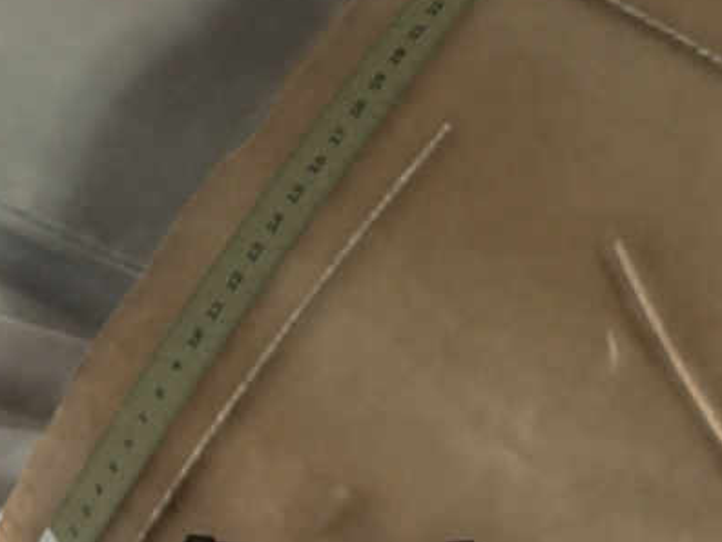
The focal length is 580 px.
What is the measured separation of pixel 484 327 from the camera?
13.4 centimetres

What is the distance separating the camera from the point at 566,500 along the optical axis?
0.12 meters

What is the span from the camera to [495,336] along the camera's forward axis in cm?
13.3

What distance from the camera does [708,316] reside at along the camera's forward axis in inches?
4.56

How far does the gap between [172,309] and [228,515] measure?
0.206 ft

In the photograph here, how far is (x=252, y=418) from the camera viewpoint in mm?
149

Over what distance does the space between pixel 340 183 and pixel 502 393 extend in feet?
0.23

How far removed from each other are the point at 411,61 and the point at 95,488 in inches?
6.35

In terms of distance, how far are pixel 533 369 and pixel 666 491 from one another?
43mm

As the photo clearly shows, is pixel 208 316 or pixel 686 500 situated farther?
pixel 208 316

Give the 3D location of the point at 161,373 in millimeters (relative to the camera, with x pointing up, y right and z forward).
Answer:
(-30, -58, 160)

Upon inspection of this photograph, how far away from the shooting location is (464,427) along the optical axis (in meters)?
0.13

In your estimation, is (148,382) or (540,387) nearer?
(540,387)

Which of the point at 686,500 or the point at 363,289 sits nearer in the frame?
the point at 686,500

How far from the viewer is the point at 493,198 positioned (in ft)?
0.46

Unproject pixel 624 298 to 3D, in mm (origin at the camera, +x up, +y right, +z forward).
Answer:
(-7, 61, 124)

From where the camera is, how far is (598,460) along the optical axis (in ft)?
0.38
